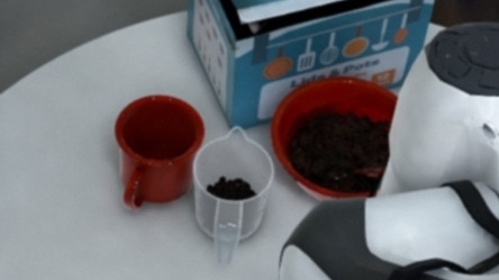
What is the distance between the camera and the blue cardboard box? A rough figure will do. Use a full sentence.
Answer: The blue cardboard box sits 1.4 metres from the camera.
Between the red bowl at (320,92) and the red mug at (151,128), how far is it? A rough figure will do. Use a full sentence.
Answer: The segment joining the red mug at (151,128) and the red bowl at (320,92) has a length of 0.2 metres.
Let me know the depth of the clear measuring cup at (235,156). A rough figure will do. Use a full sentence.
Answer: Seen from the camera, the clear measuring cup at (235,156) lies at a depth of 1.4 metres.
